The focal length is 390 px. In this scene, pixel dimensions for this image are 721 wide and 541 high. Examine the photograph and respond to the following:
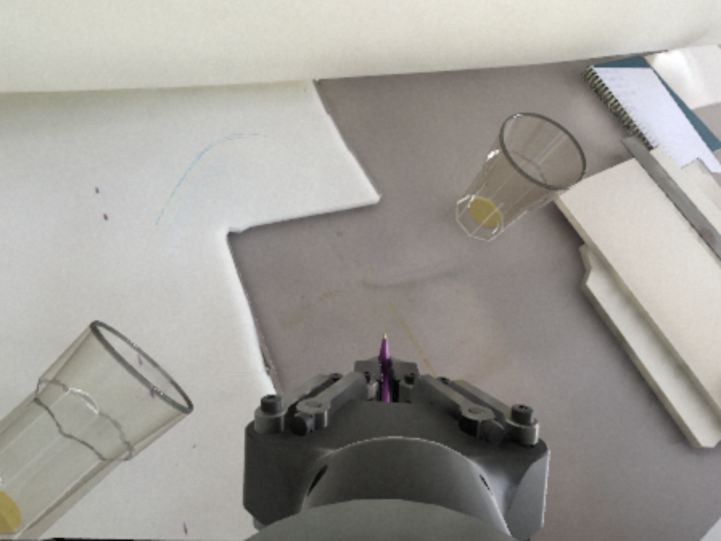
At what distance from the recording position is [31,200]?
339mm

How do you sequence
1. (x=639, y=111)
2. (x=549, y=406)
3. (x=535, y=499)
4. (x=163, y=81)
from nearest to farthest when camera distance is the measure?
(x=535, y=499) → (x=163, y=81) → (x=549, y=406) → (x=639, y=111)

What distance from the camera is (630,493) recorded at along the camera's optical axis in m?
0.369

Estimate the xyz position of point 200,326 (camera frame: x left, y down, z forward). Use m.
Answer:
(0.134, 0.046, 0.330)

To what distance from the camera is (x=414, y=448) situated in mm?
90

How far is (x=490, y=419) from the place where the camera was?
4.71 inches

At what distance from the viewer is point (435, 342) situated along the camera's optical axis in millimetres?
387

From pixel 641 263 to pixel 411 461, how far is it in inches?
19.81

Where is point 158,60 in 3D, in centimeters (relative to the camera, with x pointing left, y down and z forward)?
(16.5, -17.1, 32.3)

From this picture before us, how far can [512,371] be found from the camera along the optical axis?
1.290 feet

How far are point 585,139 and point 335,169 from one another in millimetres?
395

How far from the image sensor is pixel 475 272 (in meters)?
0.432

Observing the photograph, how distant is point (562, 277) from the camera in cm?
45.8

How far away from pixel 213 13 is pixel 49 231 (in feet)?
0.729

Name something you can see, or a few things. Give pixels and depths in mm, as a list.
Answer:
- drinking glass (24,451): 216 mm
- cream rectangular slab (659,248): 485 mm
- book (604,95): 627 mm

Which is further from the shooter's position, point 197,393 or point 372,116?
point 372,116

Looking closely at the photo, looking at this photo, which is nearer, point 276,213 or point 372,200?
point 276,213

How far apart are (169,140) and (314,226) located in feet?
0.545
